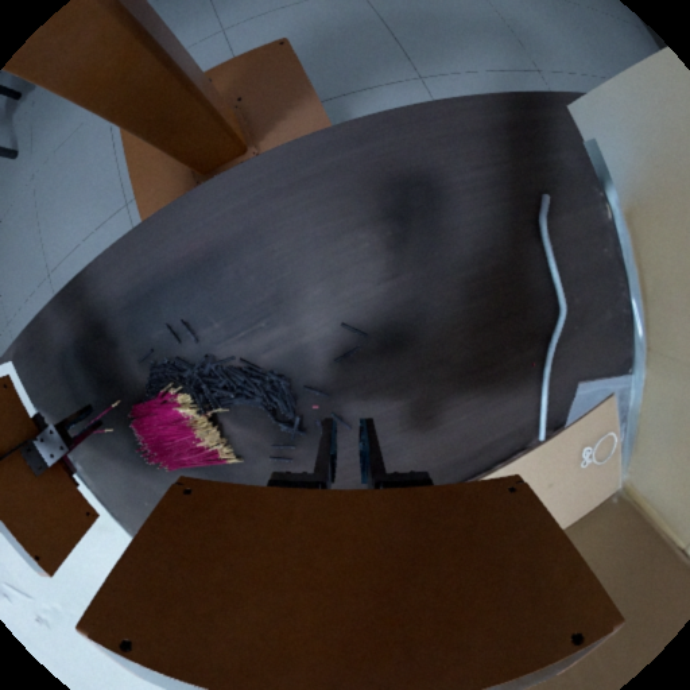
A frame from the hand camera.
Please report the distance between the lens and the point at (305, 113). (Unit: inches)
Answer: 23.4 inches
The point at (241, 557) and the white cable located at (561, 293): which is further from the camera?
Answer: the white cable located at (561, 293)
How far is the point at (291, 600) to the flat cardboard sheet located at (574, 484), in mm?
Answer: 387 millimeters
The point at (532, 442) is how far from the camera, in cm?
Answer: 27.8 centimeters
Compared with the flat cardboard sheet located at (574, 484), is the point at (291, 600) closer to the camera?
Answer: yep
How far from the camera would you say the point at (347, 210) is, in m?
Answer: 0.224 meters
